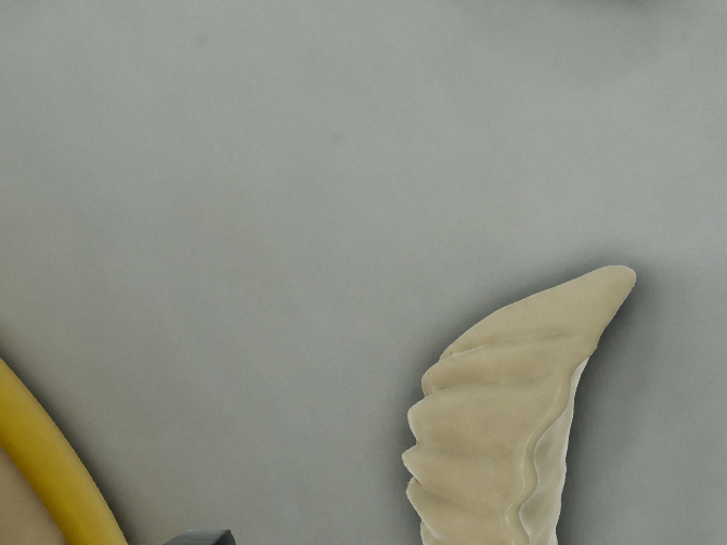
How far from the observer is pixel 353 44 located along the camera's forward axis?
0.701ft

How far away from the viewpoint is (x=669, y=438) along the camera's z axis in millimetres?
226

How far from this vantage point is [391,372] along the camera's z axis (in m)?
0.225

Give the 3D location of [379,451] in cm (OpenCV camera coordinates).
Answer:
(0.2, 2.6, 22.8)

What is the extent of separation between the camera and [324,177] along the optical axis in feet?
0.716

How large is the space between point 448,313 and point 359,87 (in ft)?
0.114

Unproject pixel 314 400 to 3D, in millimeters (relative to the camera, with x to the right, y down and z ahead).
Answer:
(-7, 19, 226)

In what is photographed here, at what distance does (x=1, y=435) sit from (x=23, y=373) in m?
0.015

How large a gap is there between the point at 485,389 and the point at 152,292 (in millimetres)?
51

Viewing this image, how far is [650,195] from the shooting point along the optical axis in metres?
0.217

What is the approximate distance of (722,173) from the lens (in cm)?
21.6

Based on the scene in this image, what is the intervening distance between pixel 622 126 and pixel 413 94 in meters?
0.029

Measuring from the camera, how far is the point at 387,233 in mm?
220

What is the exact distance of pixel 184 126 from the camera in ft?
0.712
